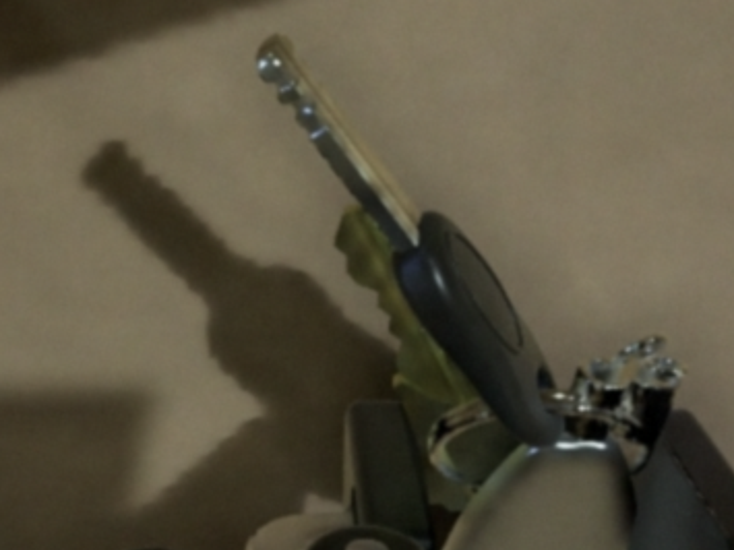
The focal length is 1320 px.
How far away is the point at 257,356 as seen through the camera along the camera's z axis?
187 mm

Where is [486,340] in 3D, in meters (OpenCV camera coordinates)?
(0.013, 0.007, 0.145)

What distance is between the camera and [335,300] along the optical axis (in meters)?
0.185

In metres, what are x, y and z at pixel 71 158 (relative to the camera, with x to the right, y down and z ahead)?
(-0.040, -0.016, 0.175)

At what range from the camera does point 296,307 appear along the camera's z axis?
185 millimetres

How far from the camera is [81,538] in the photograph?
0.640 ft

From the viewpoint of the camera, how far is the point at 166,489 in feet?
0.634

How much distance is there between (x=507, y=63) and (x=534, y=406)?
0.161 ft

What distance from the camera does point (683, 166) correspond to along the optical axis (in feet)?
0.596

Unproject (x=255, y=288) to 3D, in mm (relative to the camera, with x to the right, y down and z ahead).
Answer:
(-16, 2, 183)

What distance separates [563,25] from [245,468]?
0.077 meters

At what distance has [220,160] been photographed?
0.177 metres

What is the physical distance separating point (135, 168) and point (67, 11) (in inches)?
0.90

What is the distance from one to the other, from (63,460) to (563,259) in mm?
77

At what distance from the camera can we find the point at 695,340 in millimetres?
191

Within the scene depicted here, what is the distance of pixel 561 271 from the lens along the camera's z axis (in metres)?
0.186
